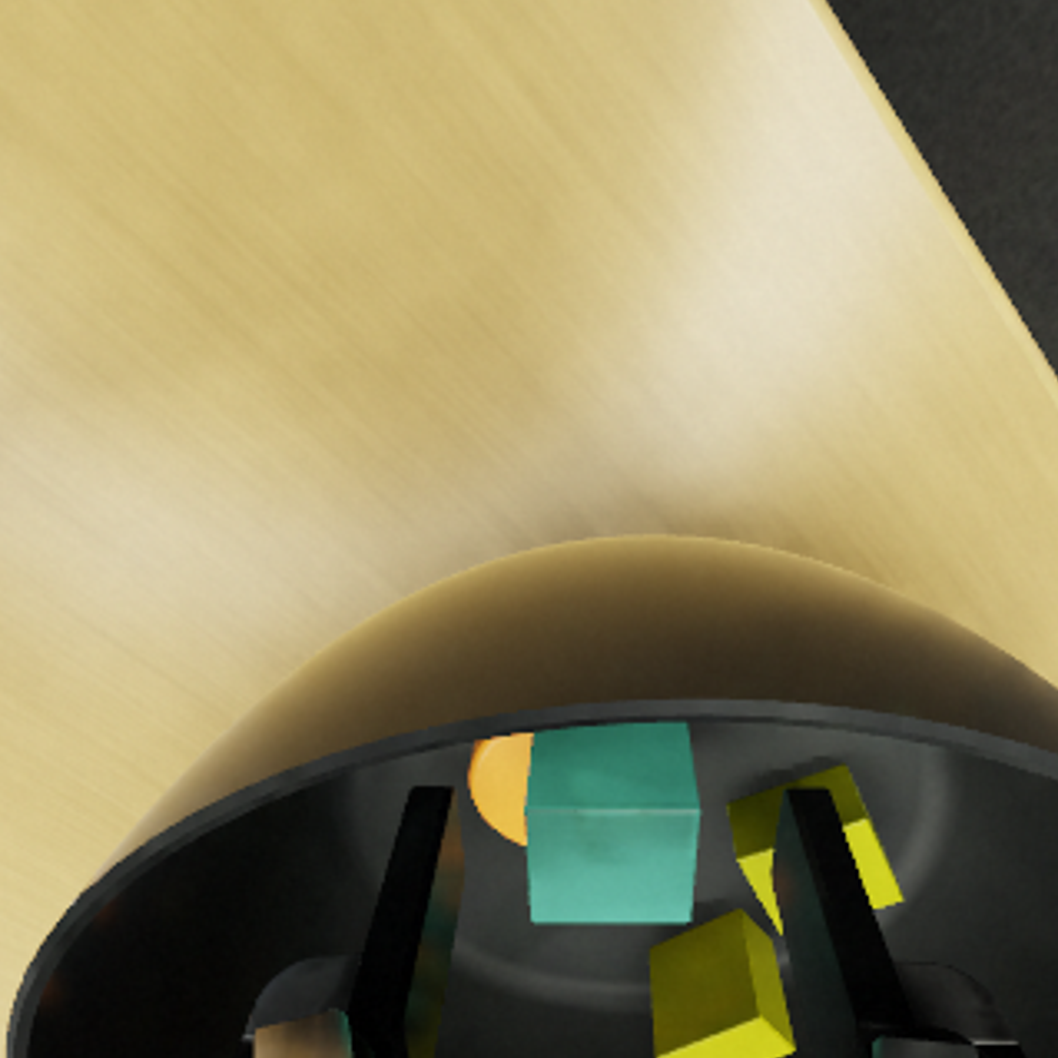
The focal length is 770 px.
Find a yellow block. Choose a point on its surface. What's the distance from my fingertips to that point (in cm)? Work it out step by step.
Where the fingertips would meet: at (617, 816), depth ≈ 12.7 cm
Yellow block: at (711, 963), depth ≈ 17.1 cm
Forward = object depth − fingertip depth = 17.1 − 12.7 = 4.4 cm
Right of the fingertips ≈ 2.2 cm
Down from the fingertips ≈ 4.7 cm
Total distance = √(forward² + right² + down²) = √(4.4² + 2.2² + 4.7²) = 6.8 cm
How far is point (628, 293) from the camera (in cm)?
11.6
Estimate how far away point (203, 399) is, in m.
0.12
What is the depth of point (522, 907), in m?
0.18
